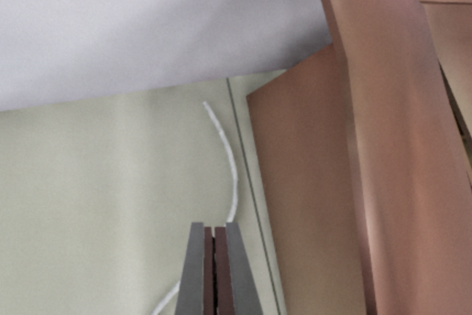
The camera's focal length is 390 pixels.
Query: How far would my fingertips travel in a straight line to get to the long thin strand at [234, 208]? (in inches) Roughly is fine.
Result: 5
